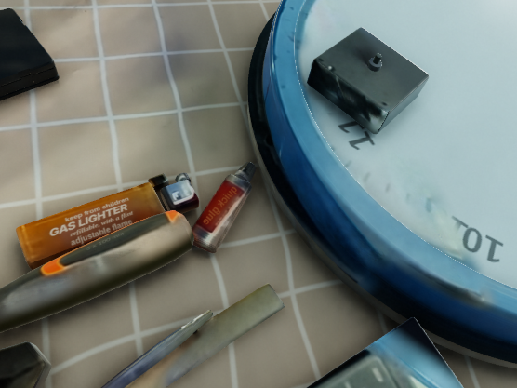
How wide is the clock movement seen at x=374, y=82 from the gripper's point of view?
5.6 cm
For the screwdriver seen at x=123, y=247 and the clock movement seen at x=374, y=82, whose distance to the camera is larger?
the clock movement
i need the depth for the black square clock movement seen at x=14, y=60
26.4 cm
